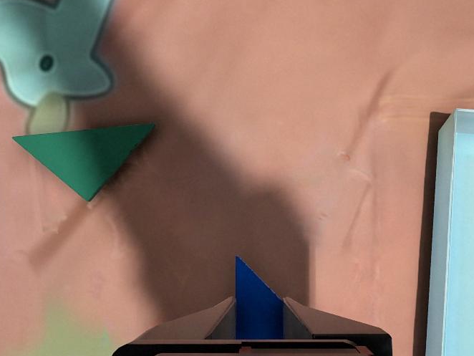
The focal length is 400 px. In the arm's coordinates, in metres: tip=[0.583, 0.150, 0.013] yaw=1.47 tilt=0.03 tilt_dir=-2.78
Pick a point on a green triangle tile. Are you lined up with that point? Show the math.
Green triangle tile: pixel (93, 167)
Where the gripper would land: (260, 313)
Offset right in the image: about -0.096 m
Offset up in the image: about 0.081 m
Image right, in the arm's axes = (cos(yaw), sin(yaw)) = (cos(1.47), sin(1.47)) = (0.101, 0.995)
Image up, in the arm's axes = (-sin(yaw), cos(yaw)) = (-0.995, 0.101)
Move = offset right * image right + offset up * image up = -0.096 * (0.101, 0.995) + 0.081 * (-0.995, 0.101) = (-0.090, -0.087) m
Target = tip + move = (0.583, 0.150) + (-0.090, -0.087) = (0.493, 0.063) m
Distance to move = sqrt((-0.090)^2 + (-0.087)^2) = 0.125 m
Lined up (within 0.02 m)? 0.125 >= 0.02, so no
